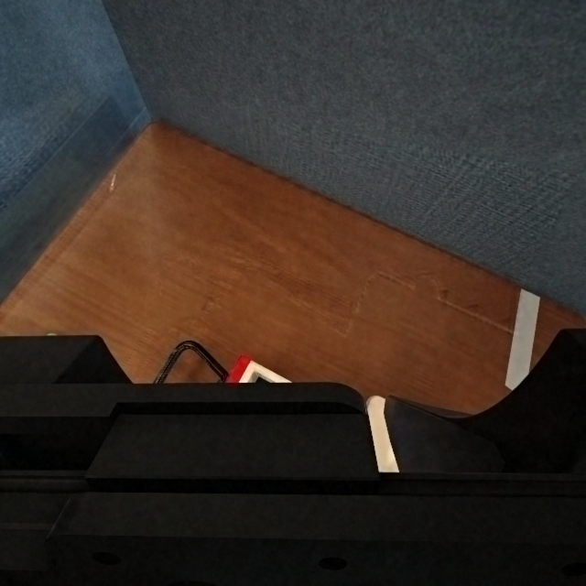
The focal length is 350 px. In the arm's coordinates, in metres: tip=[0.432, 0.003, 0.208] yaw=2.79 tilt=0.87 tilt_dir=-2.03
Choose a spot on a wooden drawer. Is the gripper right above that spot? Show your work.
Wooden drawer: at (248, 367)
Spot straight below the gripper: (295, 404)
Error right in the picture ≈ -0.040 m
Error up in the picture ≈ 0.028 m
Picture right, in the arm's axes = (cos(yaw), sin(yaw)) = (cos(2.79), sin(2.79)) = (-0.939, 0.344)
Picture up, in the arm's axes = (-sin(yaw), cos(yaw)) = (-0.344, -0.939)
Move = error right × picture right + error up × picture up = -0.040 × (-0.939, 0.344) + 0.028 × (-0.344, -0.939) = (0.028, -0.040) m
New position = tip + move = (0.432, 0.003) + (0.028, -0.040) = (0.460, -0.037) m
Length of the move = √(0.028² + (-0.040)²) = 0.049 m
Lined up (within 0.02 m)? 0.049 ≥ 0.02, so no
